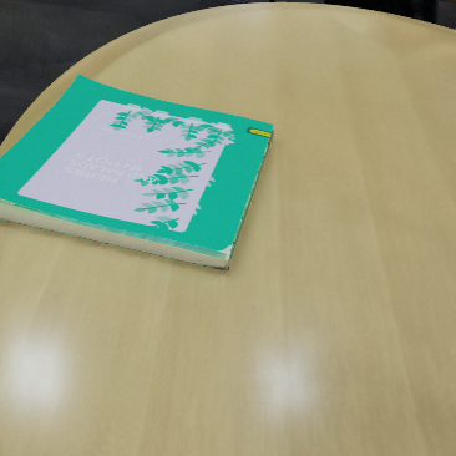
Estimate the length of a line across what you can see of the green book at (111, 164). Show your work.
Real size ≈ 19.3 cm
Edge pixels: (17, 141), (252, 200)
Size in pixels = sqrt((252 - 17)^2 + (200 - 141)^2) = 242 px
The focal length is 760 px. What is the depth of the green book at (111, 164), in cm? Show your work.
Depth = focal length * real size / size in pixels = 760 * 19.3 / 242 = 60.6 cm
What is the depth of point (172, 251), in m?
0.519
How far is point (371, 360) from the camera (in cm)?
46.1
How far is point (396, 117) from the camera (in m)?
0.788
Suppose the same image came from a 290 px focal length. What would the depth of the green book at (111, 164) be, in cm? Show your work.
Depth = focal length * real size / size in pixels = 290 * 19.3 / 242 = 23.1 cm
